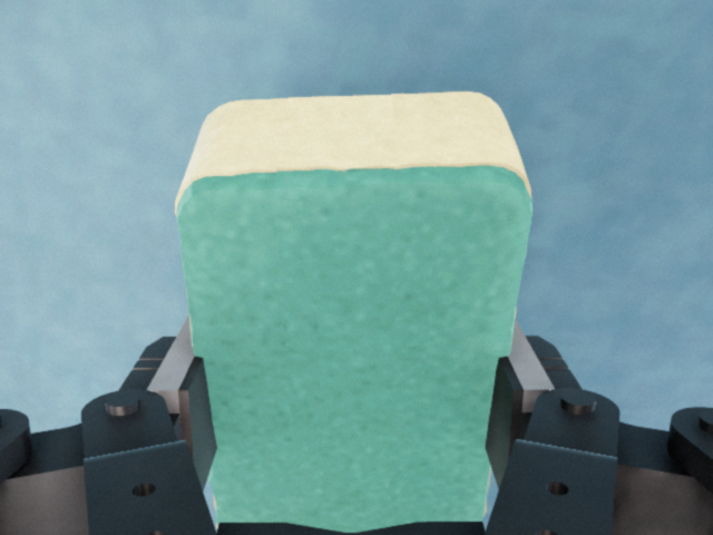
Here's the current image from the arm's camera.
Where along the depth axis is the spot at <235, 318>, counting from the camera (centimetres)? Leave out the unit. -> 12.6
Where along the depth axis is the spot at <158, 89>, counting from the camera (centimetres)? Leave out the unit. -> 19.3
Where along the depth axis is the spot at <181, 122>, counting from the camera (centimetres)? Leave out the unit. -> 19.9
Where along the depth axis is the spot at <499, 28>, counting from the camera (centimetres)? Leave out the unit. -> 18.5
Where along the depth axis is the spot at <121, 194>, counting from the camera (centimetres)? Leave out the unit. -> 21.1
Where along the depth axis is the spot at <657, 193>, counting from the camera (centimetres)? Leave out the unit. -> 21.2
